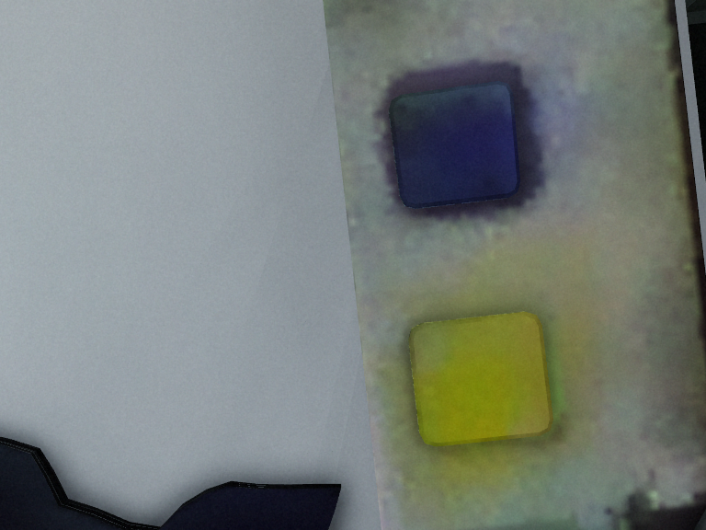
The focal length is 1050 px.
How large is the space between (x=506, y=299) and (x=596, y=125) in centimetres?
4.0

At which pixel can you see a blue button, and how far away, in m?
(449, 146), 0.213 m

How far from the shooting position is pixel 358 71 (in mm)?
216

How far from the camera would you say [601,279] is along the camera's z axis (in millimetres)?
216

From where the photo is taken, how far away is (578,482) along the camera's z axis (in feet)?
0.71

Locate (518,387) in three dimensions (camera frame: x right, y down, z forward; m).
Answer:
(0.034, 0.025, 0.213)

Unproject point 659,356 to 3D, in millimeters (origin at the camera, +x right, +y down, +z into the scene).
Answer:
(63, 19, 215)

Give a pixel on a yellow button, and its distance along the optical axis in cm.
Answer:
(457, 357), 21.3 cm

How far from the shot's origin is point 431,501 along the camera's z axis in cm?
21.6

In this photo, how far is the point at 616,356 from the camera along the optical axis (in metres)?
0.21

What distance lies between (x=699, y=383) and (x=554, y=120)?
2.42 inches

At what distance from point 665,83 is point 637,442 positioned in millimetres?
74

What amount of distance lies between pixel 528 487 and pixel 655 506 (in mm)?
26

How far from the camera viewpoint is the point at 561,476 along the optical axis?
8.48 inches

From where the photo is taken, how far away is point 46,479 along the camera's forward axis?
8.32 inches

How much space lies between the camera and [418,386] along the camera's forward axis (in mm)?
213
